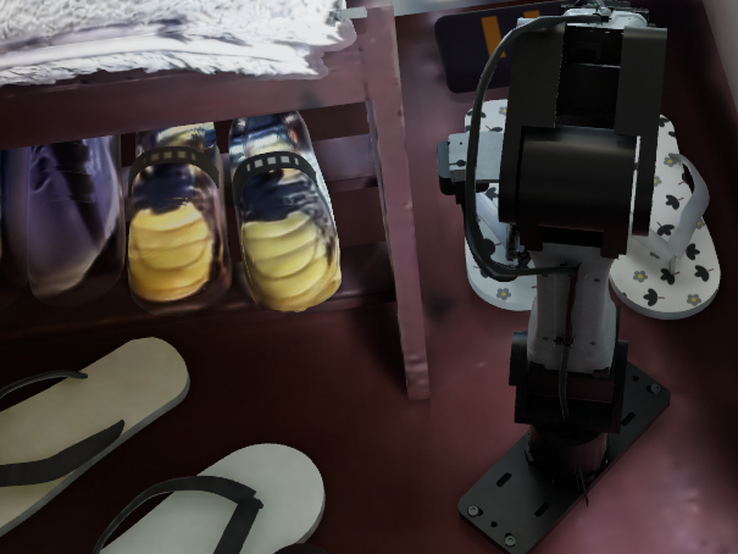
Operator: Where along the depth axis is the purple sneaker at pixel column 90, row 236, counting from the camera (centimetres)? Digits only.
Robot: 114.2
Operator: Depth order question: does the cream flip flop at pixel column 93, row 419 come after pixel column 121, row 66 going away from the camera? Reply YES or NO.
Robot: YES
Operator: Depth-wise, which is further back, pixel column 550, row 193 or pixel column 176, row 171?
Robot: pixel column 176, row 171
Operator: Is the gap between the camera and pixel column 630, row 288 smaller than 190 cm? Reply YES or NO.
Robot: YES
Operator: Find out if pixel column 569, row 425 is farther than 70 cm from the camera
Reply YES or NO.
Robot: YES
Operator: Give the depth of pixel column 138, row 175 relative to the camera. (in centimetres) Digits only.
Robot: 113.7
